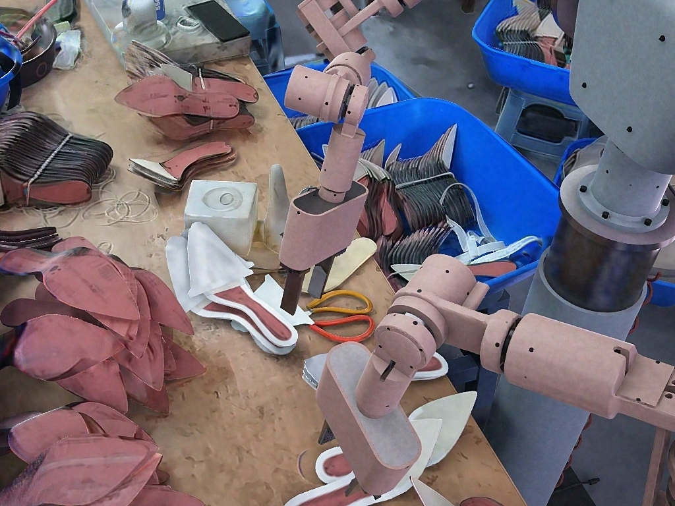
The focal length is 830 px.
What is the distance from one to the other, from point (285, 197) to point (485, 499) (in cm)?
57.8

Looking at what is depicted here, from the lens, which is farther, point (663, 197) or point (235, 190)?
point (235, 190)

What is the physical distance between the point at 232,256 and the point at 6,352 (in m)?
0.40

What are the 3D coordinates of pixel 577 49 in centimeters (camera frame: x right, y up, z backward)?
(32.6, 27.8, -113.0)

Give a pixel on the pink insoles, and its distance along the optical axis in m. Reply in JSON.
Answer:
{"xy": [192, 91], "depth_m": 1.691}

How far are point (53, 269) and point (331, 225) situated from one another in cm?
39.4

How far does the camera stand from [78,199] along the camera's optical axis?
1520 mm

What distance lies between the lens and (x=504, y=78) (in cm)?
263.0

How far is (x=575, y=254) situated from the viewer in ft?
4.14

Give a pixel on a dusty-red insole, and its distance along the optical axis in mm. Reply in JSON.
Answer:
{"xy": [94, 282], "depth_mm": 1155}

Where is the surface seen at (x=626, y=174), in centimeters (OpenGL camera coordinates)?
(40.4, 10.9, -116.0)

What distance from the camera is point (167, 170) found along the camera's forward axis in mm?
1595

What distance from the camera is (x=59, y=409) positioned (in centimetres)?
104.5

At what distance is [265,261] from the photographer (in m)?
1.43

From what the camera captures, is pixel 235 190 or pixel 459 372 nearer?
pixel 235 190

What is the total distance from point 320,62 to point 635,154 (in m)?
1.71

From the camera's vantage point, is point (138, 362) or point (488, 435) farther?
point (488, 435)

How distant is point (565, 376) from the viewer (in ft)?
2.26

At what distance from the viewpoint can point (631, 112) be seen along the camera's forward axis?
1.05 metres

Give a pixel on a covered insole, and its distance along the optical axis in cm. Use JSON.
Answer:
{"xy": [226, 286], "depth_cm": 137.0}
